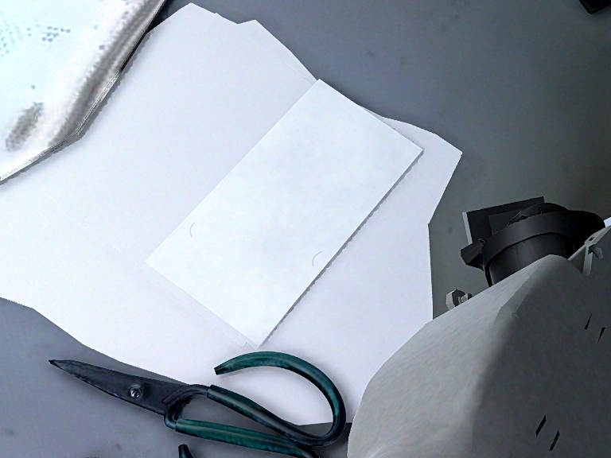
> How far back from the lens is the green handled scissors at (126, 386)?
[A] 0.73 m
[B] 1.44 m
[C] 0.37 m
B
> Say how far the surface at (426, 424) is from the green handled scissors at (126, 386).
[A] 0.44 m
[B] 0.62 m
A
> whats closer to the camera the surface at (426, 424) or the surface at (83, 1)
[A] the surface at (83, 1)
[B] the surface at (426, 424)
B
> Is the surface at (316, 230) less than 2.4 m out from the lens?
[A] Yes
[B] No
A
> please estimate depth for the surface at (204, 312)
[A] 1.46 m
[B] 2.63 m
A
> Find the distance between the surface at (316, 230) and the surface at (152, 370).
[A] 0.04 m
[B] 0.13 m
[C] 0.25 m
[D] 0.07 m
B
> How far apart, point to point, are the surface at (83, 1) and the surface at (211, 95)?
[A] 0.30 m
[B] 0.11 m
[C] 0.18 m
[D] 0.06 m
B
